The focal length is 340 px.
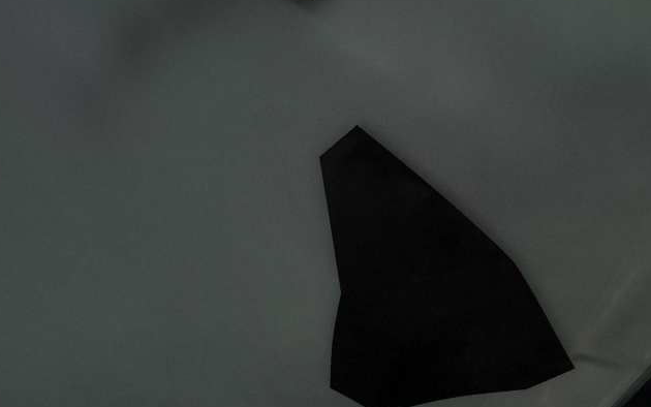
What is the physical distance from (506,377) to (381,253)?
0.076 meters

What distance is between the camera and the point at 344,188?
0.377ft

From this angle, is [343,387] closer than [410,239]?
No

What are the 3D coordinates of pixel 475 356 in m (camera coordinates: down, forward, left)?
(0.061, 0.133, -0.062)

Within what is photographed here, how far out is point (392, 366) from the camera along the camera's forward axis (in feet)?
0.451

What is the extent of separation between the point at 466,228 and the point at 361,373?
0.239ft

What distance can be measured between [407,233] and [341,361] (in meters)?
0.060

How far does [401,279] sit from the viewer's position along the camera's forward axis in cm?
12.5

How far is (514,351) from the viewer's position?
131 mm

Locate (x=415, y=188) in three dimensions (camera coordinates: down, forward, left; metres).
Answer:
(-0.006, 0.113, -0.033)

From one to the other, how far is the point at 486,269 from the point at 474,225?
0.71 inches

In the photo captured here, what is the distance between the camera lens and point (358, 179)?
0.114 m

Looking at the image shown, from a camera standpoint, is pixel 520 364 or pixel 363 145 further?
pixel 520 364

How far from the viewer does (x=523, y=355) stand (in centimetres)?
13.2

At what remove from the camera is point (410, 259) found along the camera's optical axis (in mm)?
122

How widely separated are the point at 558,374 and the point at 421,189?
0.324 feet

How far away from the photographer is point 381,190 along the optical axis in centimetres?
11.4

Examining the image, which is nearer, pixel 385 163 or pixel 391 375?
pixel 385 163

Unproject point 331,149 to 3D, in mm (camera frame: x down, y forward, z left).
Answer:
(-19, 111, -4)

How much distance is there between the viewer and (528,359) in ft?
0.434
